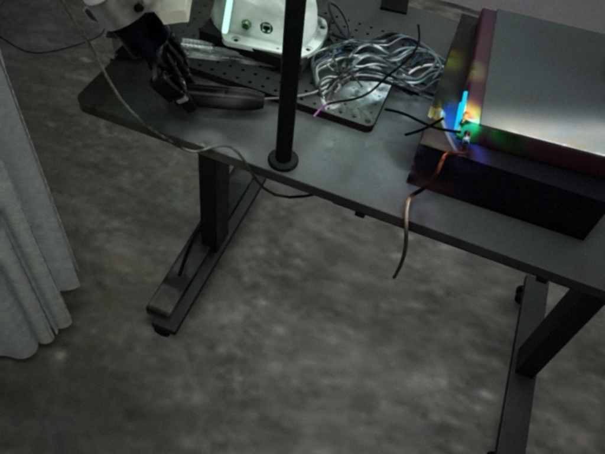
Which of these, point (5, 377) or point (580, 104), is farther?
point (5, 377)

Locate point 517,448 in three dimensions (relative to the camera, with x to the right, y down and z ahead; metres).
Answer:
(0.538, 0.552, 1.514)

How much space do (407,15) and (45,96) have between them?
1.432 meters

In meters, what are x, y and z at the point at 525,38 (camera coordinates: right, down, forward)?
(0.397, -0.336, 1.079)

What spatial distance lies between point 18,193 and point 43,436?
1.929 feet

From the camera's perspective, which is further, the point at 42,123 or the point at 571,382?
the point at 42,123

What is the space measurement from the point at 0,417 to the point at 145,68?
37.23 inches

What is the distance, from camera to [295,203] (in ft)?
6.633

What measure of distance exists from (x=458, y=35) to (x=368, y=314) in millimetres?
904

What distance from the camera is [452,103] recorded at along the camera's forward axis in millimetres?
1015

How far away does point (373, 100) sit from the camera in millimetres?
1115

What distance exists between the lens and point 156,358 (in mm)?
1622

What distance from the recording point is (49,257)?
5.085ft

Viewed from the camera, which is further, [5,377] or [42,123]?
[42,123]

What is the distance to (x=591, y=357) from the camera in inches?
70.88

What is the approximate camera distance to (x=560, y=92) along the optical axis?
0.990 meters

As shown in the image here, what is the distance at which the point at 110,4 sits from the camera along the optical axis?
2.810 ft
